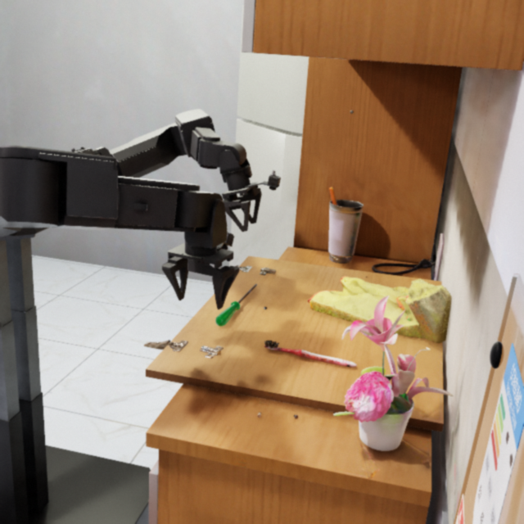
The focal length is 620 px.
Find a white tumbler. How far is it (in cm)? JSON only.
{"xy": [341, 241], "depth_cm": 173.9}
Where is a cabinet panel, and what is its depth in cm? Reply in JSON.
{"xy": [250, 15], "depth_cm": 72.5}
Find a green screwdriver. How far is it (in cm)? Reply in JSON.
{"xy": [226, 317], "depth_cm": 126.5}
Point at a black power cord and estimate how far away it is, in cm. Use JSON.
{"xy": [425, 263], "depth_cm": 176.5}
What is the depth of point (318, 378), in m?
1.090
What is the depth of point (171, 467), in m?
0.957
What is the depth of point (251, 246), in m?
2.913
